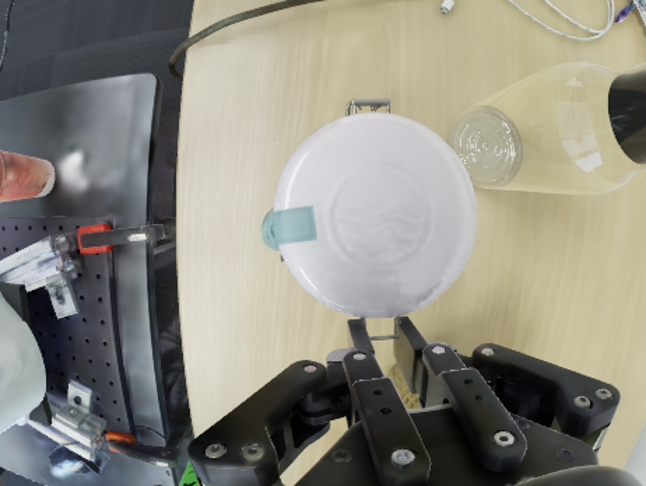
Query: I'd like to know which is nearer the camera: the surface at (101, 196) or the clear glass carafe at (578, 108).
[A] the clear glass carafe at (578, 108) [B] the surface at (101, 196)
Result: A
Query: Give me the depth of the pale canister at (343, 224).
[A] 5 centimetres [B] 15 centimetres [C] 9 centimetres [D] 3 centimetres
Result: B
Query: Estimate how far the pale canister at (343, 224) lies from the clear glass carafe at (578, 108) in the physical scene.
[A] 28 centimetres [B] 14 centimetres
Result: B
Query: Please identify which of the surface at (264, 79) and the surface at (434, 374) is nearest the camera.
[A] the surface at (434, 374) [B] the surface at (264, 79)
Result: A
Query: Q: distance between the surface at (434, 374) and the surface at (175, 399)?
[A] 45 centimetres [B] 63 centimetres [C] 89 centimetres
Result: A
Query: How far away from the viewer does the surface at (207, 425) sit?
[A] 21 centimetres [B] 13 centimetres [C] 35 centimetres [D] 8 centimetres
Result: C
